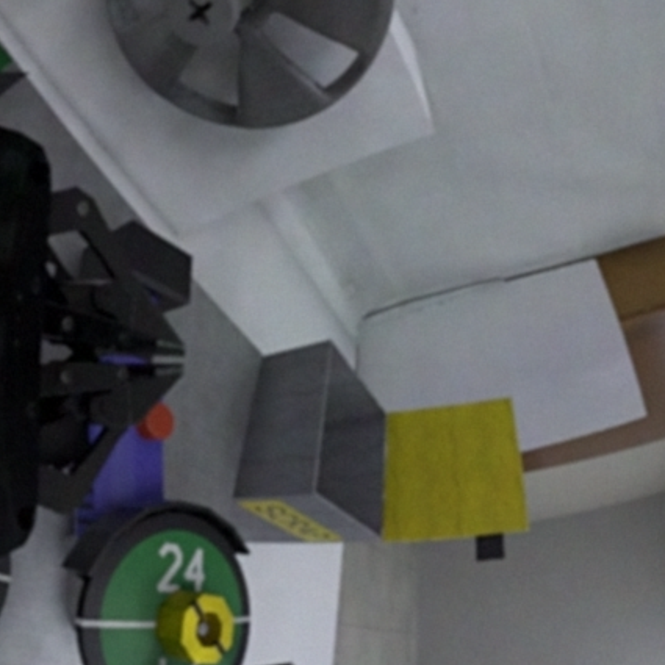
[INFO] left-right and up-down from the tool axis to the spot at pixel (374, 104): Right by 6.8cm, up by 28.9cm
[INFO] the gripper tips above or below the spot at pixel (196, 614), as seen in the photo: Above
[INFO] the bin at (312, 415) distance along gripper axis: 29.1cm
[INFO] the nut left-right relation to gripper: Left
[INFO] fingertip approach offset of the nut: 2.0cm
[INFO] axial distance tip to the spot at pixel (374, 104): 29.4cm
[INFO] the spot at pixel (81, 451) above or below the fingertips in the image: Below
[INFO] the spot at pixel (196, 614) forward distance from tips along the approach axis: 3.2cm
